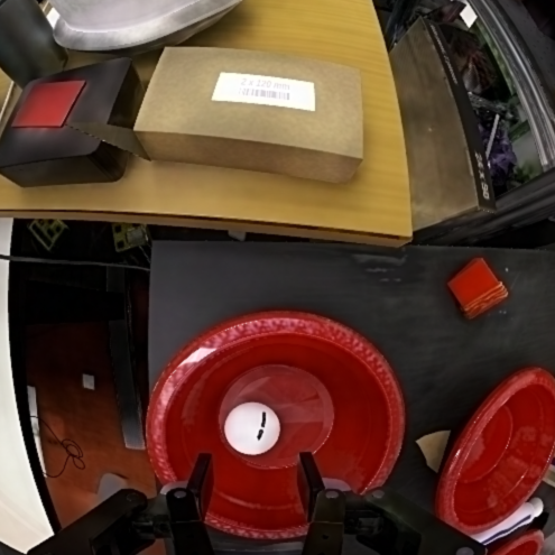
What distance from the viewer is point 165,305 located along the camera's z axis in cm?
22.6

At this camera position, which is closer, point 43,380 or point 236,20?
point 236,20

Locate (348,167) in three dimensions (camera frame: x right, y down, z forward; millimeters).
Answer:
(49, -74, 192)

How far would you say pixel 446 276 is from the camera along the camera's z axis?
0.25m

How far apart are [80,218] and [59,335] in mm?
947

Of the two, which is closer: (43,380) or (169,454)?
(169,454)

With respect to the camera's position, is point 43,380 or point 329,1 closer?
point 329,1

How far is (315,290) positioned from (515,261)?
232mm

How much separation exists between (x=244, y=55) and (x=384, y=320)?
235mm

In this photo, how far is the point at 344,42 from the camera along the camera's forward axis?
0.24 meters

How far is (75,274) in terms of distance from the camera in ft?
2.98

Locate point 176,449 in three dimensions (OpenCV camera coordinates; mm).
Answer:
(-66, 119, 176)

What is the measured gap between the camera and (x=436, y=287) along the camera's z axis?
24.6cm

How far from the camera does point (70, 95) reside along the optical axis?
160 millimetres

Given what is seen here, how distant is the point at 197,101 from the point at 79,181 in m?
0.12

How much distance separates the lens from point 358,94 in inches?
7.17

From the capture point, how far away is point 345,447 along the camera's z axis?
0.21 meters
